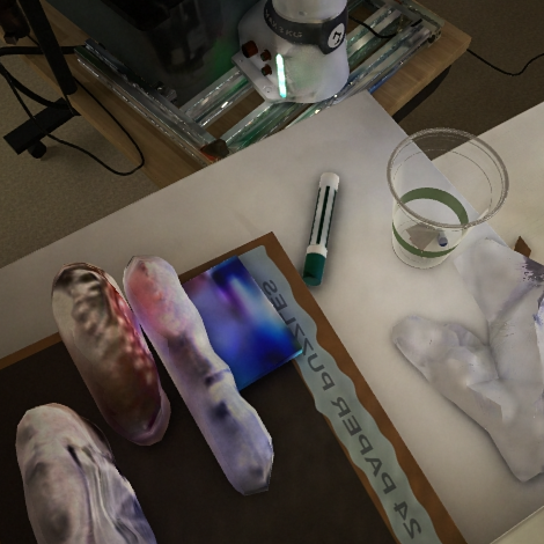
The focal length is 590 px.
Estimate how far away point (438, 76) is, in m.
1.087
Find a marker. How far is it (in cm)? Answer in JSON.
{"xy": [321, 208], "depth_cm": 55.8}
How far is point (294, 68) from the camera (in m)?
0.906
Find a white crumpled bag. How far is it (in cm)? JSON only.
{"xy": [530, 354], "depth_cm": 47.8}
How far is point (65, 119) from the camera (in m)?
1.865
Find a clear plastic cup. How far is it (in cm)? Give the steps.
Position in the image: (428, 163)
Opposite edges: (392, 227), (487, 143)
Apparent size = sqrt((487 - 392)^2 + (227 - 143)^2) = 127 px
Actual size ≈ 10.2 cm
Distance = focal length * actual size / apparent size = 590 * 10.2 / 127 = 47.4 cm
